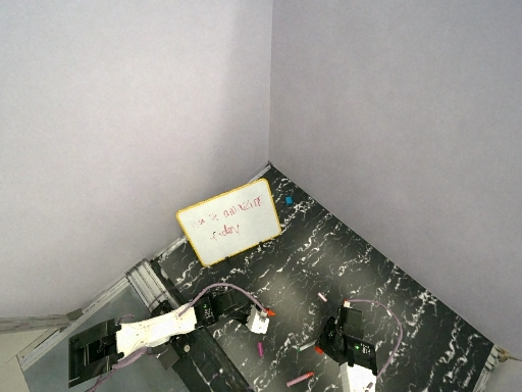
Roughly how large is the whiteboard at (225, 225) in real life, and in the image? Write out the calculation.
True span ~ 35.7 cm
Edges: (188, 240), (275, 206)
Span in the image = sqrt((275 - 188)**2 + (240 - 206)**2) = 93 px
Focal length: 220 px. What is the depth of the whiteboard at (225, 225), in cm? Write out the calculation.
Depth = focal length * true span / span in the image = 220 * 35.7 / 93 = 84.5 cm
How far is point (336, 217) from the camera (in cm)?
101.3
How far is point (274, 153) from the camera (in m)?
1.056
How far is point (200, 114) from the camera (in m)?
0.649
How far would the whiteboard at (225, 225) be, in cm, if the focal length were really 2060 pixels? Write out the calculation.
Depth = focal length * true span / span in the image = 2060 * 35.7 / 93 = 790.8 cm
